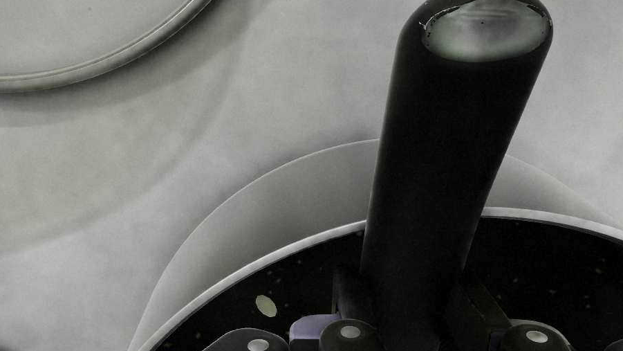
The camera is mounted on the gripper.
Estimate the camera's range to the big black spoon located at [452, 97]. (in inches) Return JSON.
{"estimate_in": 4.2}
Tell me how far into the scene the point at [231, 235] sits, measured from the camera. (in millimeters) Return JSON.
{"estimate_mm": 192}
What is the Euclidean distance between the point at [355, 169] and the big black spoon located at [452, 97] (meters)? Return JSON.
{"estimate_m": 0.095}
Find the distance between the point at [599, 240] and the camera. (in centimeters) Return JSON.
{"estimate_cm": 25.9}
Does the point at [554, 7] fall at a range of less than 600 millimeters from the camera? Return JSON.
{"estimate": true}
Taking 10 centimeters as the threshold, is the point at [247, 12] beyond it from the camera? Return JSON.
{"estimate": true}
